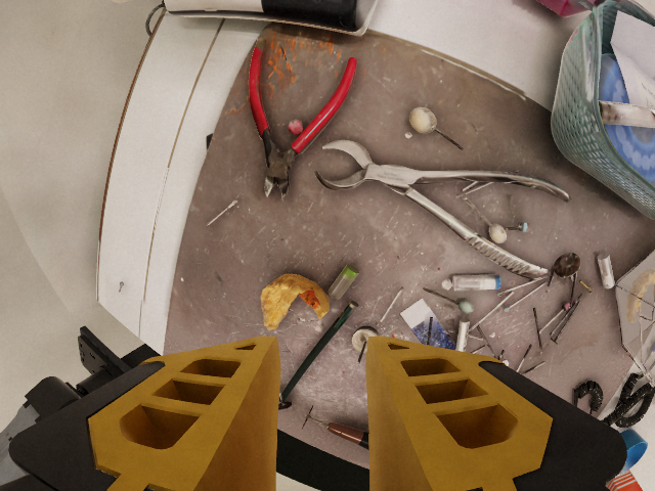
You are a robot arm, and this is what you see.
<question>how far the small tube at (338, 288) from the small white vial at (606, 283)</question>
<answer>230 mm</answer>
<question>distance camera the red handled wire cutters at (277, 158)</question>
<answer>221 mm</answer>
<question>camera to the black coiled cord at (626, 399) distance pls</question>
<answer>170 mm</answer>
<question>Between the black coiled cord at (626, 399) and pixel (630, 252), what's the distance?</question>
<answer>168 mm</answer>
<question>Estimate the camera's range to the small tube at (338, 288).</question>
<answer>223 mm</answer>
<question>Tell me the distance between the camera and the small white vial at (606, 283).</question>
<answer>168 mm</answer>
<question>What's the distance from my viewpoint to the yellow dental cast at (276, 308)?</question>
<answer>235 mm</answer>
